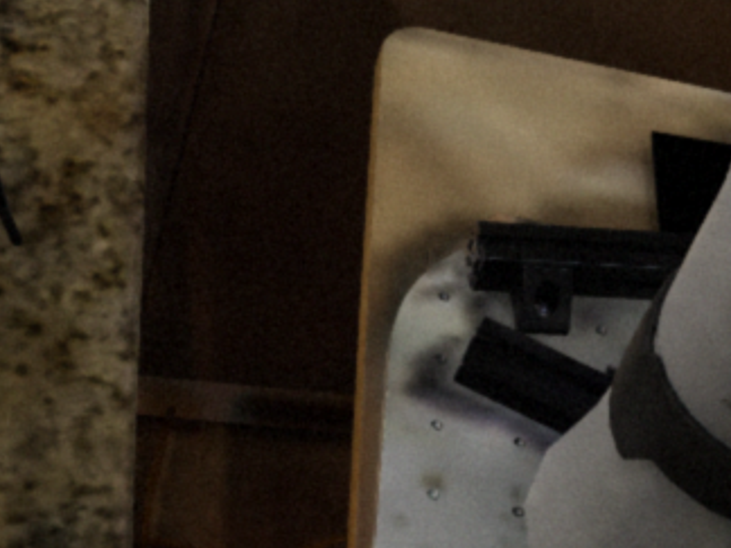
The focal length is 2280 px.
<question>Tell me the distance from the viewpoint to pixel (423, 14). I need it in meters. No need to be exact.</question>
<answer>1.6 meters</answer>
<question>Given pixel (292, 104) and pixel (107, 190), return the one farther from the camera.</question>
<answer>Pixel (292, 104)</answer>
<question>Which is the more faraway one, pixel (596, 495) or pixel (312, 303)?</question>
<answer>Pixel (312, 303)</answer>
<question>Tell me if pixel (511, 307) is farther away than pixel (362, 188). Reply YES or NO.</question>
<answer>NO</answer>
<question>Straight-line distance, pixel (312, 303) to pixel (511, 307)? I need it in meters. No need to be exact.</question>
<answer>0.7 meters</answer>
